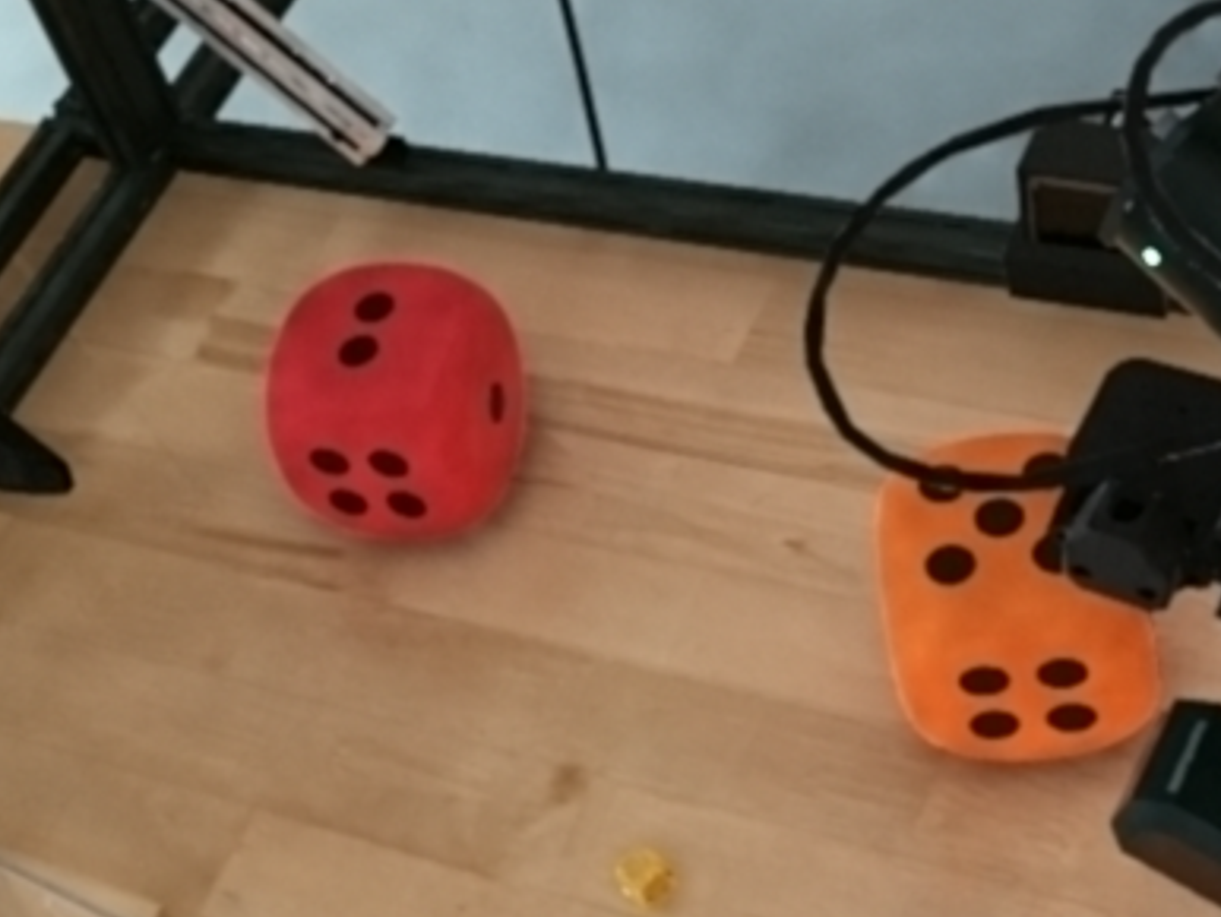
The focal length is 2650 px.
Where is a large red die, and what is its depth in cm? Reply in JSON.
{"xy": [415, 343], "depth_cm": 98.2}
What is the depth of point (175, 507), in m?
1.073
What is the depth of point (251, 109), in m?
2.465
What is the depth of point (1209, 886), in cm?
68.5
